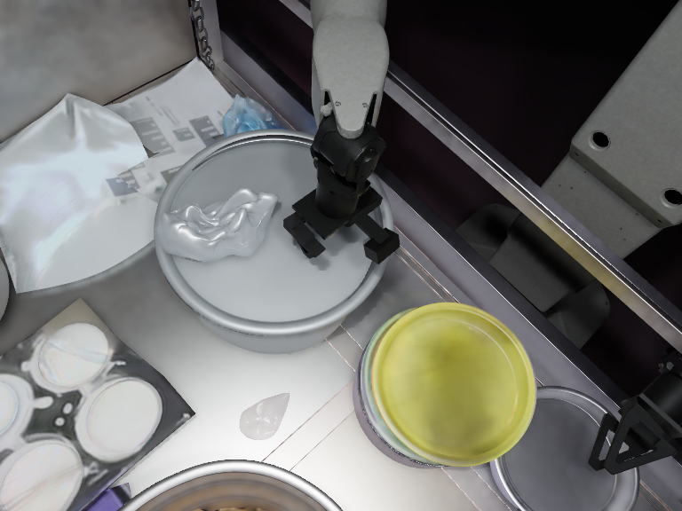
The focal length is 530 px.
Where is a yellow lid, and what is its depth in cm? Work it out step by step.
Location: (455, 350)
Edges: (394, 323), (514, 444)
Size in pixels = √((514 - 394)² + (444 - 323)²) = 170 px
Physical size ≈ 25.4 cm
Depth = focal length · physical size / size in pixels = 530 · 25.4 / 170 = 79.2 cm
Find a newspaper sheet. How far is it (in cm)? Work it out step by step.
Location: (153, 122)
Edges: (136, 133), (224, 87)
Size in pixels = √((224 - 136)² + (133 - 87)²) = 99 px
Physical size ≈ 22.0 cm
Depth = focal length · physical size / size in pixels = 530 · 22.0 / 99 = 117.8 cm
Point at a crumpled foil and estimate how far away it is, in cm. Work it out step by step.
Location: (230, 227)
Edges: (158, 234), (269, 219)
Size in pixels = √((269 - 158)² + (234 - 219)²) = 112 px
Physical size ≈ 17.0 cm
Depth = focal length · physical size / size in pixels = 530 · 17.0 / 112 = 80.4 cm
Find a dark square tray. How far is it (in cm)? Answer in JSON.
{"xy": [35, 412], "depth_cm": 83.9}
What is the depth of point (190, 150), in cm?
112.0
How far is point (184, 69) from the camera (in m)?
1.194
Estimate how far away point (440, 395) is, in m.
0.830
